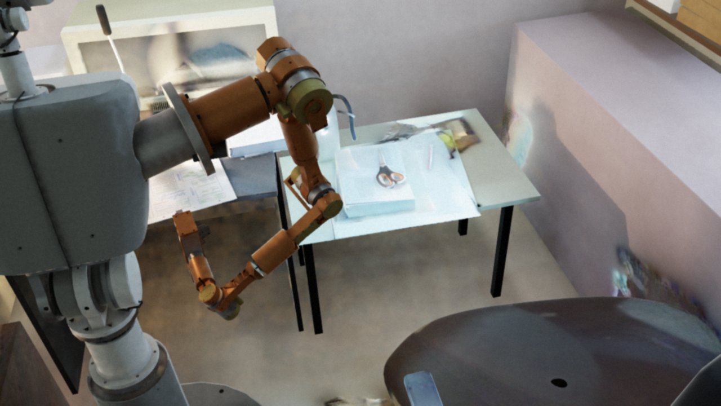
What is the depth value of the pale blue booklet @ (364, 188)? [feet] 6 feet or so.
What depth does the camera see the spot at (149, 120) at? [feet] The depth is 3 feet.
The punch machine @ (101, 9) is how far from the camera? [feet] I'd say 6 feet.
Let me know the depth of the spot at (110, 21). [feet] Roughly 6 feet.
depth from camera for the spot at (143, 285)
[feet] Close to 8 feet.
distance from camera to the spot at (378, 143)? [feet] Approximately 7 feet.
